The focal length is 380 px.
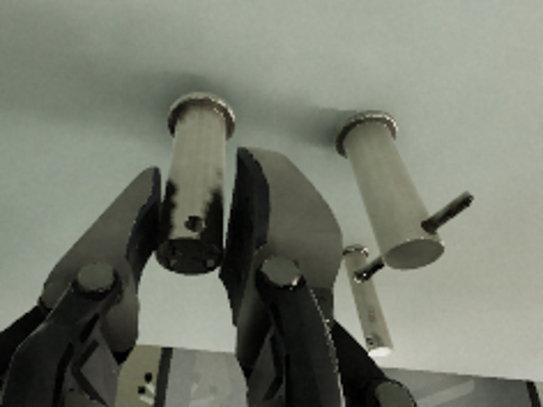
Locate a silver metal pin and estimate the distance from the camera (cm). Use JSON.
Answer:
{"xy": [194, 237], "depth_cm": 9.7}

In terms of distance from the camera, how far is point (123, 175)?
7.05 inches

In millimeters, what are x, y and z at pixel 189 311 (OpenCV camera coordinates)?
(-73, 89, 298)

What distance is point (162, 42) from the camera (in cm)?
13.3

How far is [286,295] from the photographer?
7.4 cm

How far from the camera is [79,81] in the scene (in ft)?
0.456

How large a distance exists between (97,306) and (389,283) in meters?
0.249

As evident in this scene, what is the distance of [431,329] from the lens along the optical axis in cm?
36.0

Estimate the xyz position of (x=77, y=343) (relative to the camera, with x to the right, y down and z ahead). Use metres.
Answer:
(-0.037, 0.026, 0.064)

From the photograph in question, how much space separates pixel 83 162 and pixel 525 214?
0.241 metres

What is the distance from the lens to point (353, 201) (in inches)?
8.42

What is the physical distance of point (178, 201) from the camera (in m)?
0.105

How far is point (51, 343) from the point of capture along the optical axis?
0.192 ft

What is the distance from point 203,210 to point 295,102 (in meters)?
0.077
